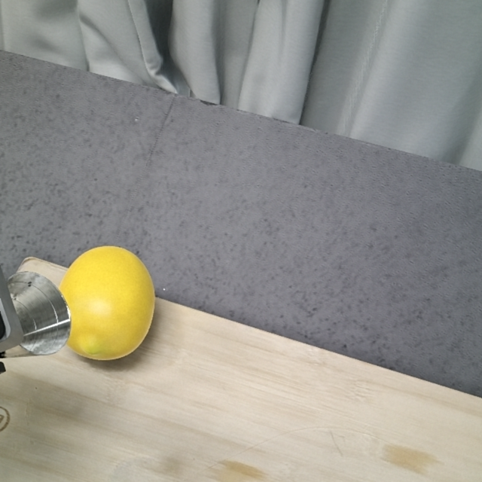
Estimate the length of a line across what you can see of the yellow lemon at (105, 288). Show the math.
Actual span: about 7.6 cm
Edge pixels: (100, 247), (116, 358)
Apparent span = sqrt((116 - 100)^2 + (358 - 247)^2) = 112 px
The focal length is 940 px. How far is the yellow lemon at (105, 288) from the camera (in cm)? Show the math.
Distance = focal length * actual span / apparent span = 940 * 7.6 / 112 = 63.8 cm
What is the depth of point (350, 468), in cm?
61.3
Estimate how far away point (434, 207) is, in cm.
82.5
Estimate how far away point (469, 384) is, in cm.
69.9
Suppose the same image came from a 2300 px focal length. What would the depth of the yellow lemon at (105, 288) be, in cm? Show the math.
Distance = focal length * actual span / apparent span = 2300 * 7.6 / 112 = 156.1 cm
